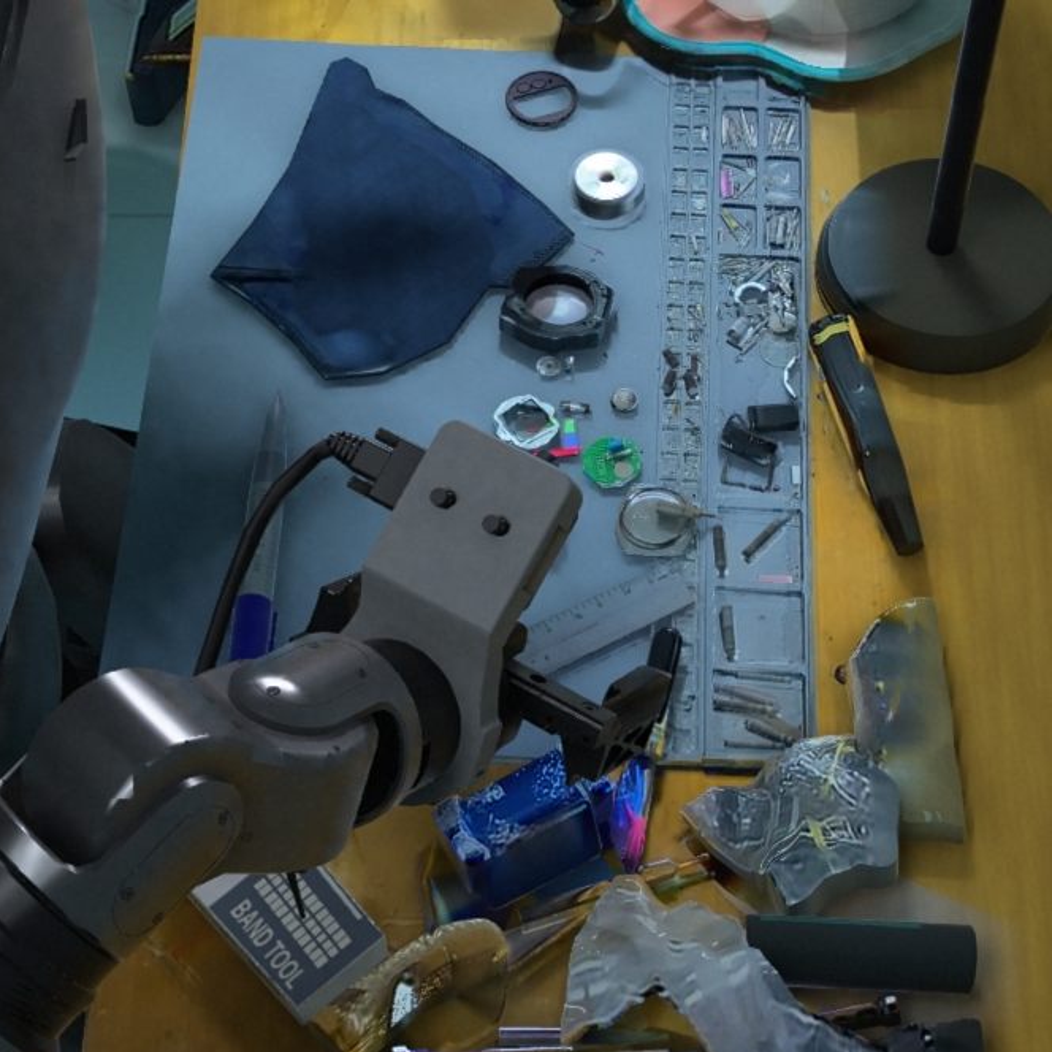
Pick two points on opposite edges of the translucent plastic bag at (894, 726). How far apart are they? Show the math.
Real size ≈ 3.9 cm
Edge pixels: (854, 732), (951, 718)
Size in the image = sqrt((951 - 854)^2 + (732 - 718)^2) = 98 px
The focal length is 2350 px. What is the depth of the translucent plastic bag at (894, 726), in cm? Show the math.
Distance = focal length * real size / size in the image = 2350 * 3.9 / 98 = 93.5 cm
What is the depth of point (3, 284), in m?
0.680
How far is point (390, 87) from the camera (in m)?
1.119
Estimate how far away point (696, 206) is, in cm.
107.4
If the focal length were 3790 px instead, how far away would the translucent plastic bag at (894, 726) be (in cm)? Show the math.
Distance = focal length * real size / size in the image = 3790 * 3.9 / 98 = 150.8 cm
